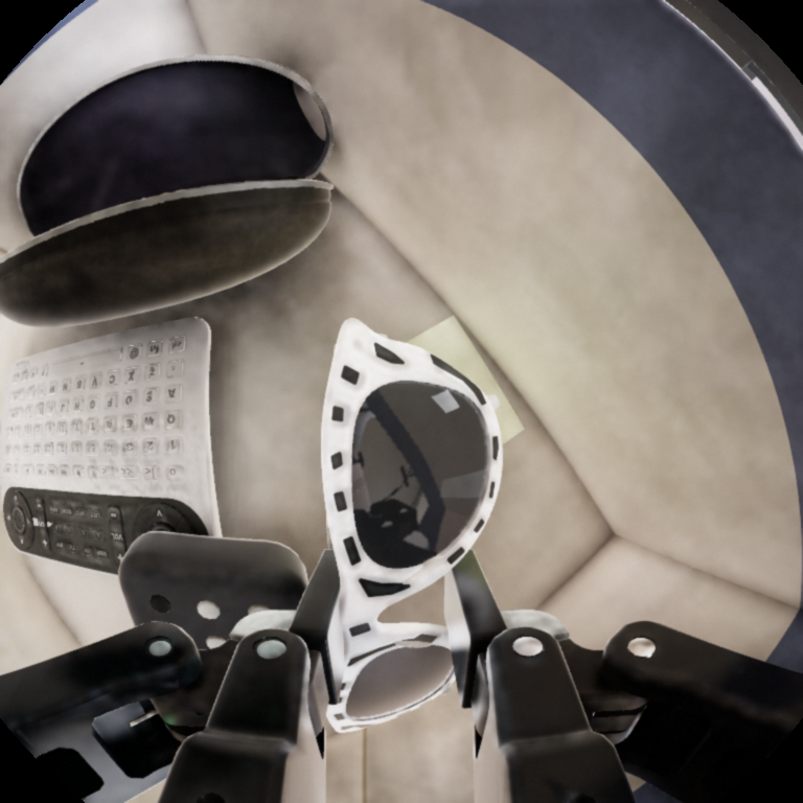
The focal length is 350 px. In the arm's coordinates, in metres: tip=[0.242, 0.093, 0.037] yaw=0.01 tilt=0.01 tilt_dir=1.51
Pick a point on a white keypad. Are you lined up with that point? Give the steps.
White keypad: pixel (117, 411)
Spot straight below the gripper: (399, 531)
Gap right in the picture ≈ -0.098 m
Gap up in the picture ≈ 0.045 m
Picture right, in the arm's axes = (cos(yaw), sin(yaw)) = (cos(0.01), sin(0.01)) = (1.000, 0.010)
Picture up, in the arm's axes = (-sin(yaw), cos(yaw)) = (-0.010, 1.000)
Move = gap right × picture right + gap up × picture up = -0.098 × (1.000, 0.010) + 0.045 × (-0.010, 1.000) = (-0.098, 0.044) m
New position = tip + move = (0.242, 0.093) + (-0.098, 0.044) = (0.144, 0.137) m
Distance to move = √((-0.098)² + 0.044²) = 0.107 m
Lined up (within 0.02 m)? 0.107 ≥ 0.02, so no
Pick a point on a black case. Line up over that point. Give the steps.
Black case: pixel (212, 150)
Spot straight below the gripper: (399, 531)
Gap right in the picture ≈ -0.075 m
Gap up in the picture ≈ 0.149 m
Picture right, in the arm's axes = (cos(yaw), sin(yaw)) = (cos(0.01), sin(0.01)) = (1.000, 0.010)
Picture up, in the arm's axes = (-sin(yaw), cos(yaw)) = (-0.010, 1.000)
Move = gap right × picture right + gap up × picture up = -0.075 × (1.000, 0.010) + 0.149 × (-0.010, 1.000) = (-0.076, 0.148) m
New position = tip + move = (0.242, 0.093) + (-0.076, 0.148) = (0.166, 0.241) m
Distance to move = √((-0.076)² + 0.148²) = 0.166 m
Already lined up (within 0.02 m)? 0.166 ≥ 0.02, so no
